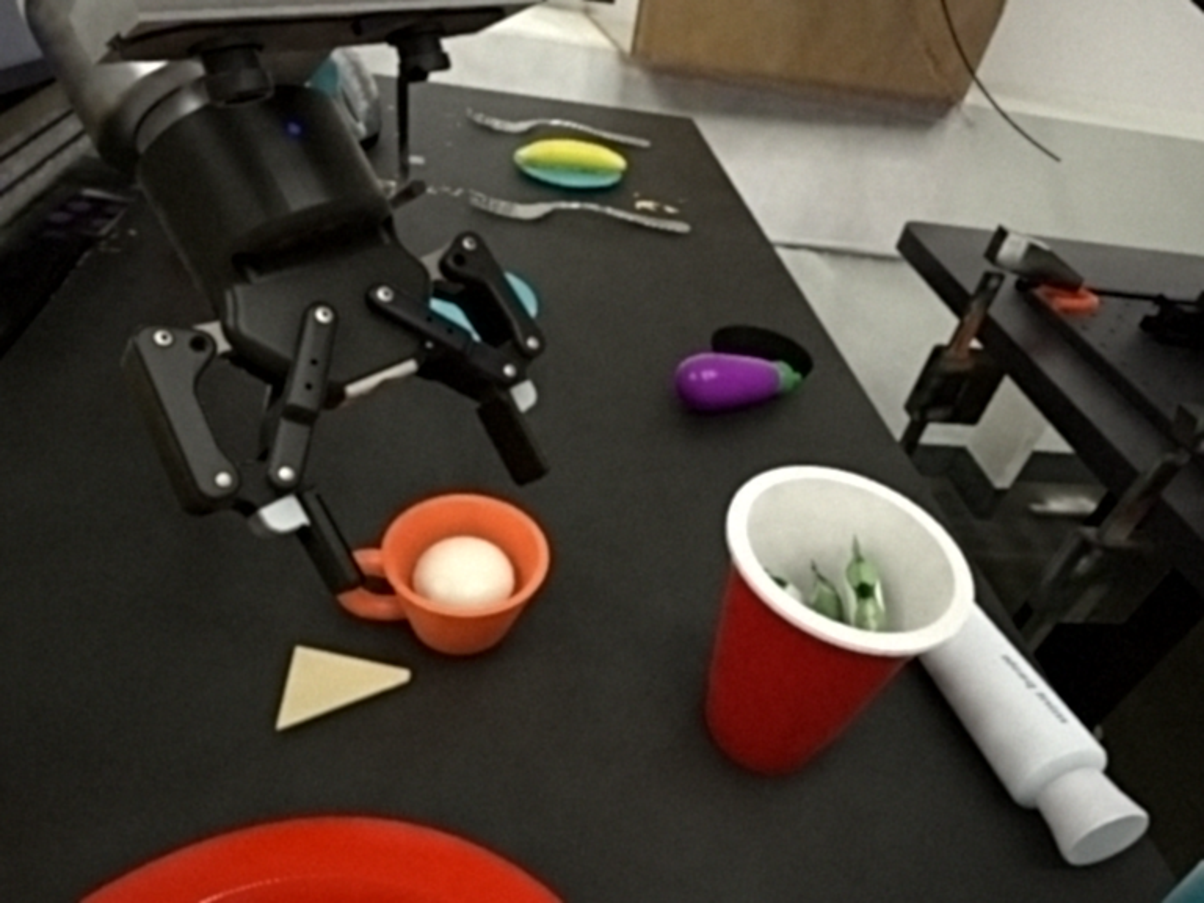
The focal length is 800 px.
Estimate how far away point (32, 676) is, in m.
0.28
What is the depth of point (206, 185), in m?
0.26
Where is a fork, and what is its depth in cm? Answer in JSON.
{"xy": [522, 209], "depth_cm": 66.1}
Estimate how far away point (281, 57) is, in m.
0.25
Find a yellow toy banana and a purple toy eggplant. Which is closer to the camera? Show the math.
Yellow toy banana: at (587, 155), depth ≈ 73.8 cm
Purple toy eggplant: at (692, 377), depth ≈ 45.7 cm
Compare the depths: 45.7 < 73.8
Closer: purple toy eggplant
